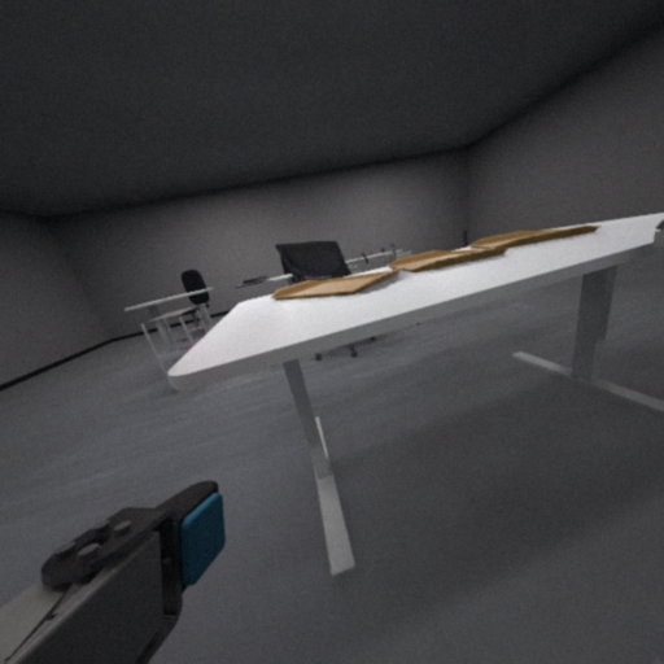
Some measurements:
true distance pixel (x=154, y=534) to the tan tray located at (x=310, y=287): 92.9 cm
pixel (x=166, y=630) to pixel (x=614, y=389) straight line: 158.9 cm
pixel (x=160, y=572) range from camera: 7.1 cm
